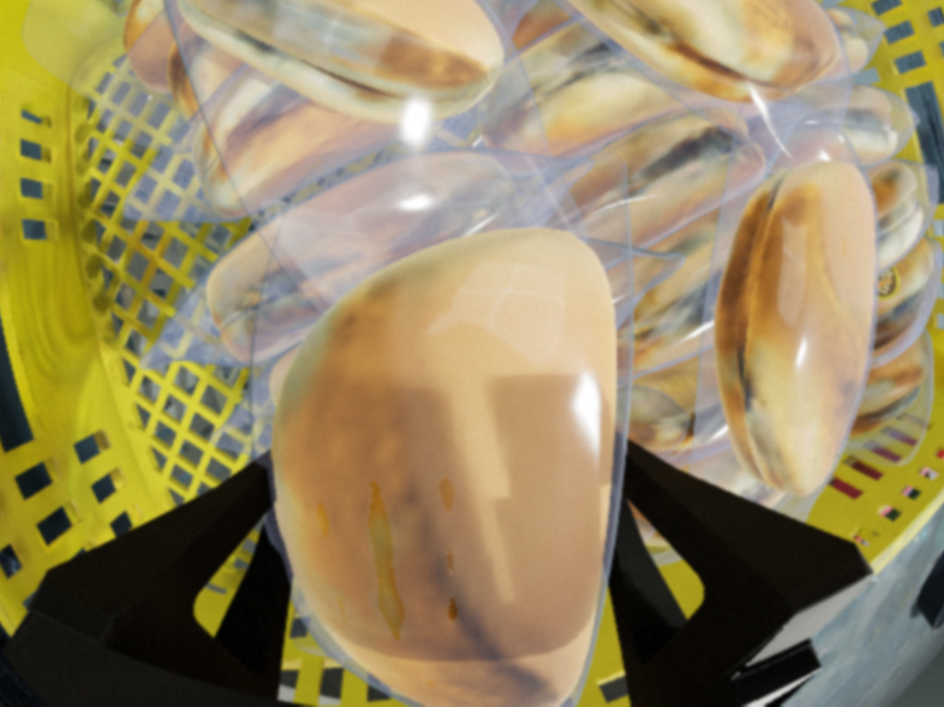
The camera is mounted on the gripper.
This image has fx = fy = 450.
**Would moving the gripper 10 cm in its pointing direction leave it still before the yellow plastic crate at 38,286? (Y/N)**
N

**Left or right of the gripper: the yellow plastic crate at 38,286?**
left

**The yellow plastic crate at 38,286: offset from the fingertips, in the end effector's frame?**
left by 22.2 cm, up by 2.0 cm and forward by 7.5 cm

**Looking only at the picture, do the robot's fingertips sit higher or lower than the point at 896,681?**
higher

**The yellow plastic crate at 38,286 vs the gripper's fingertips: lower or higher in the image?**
higher

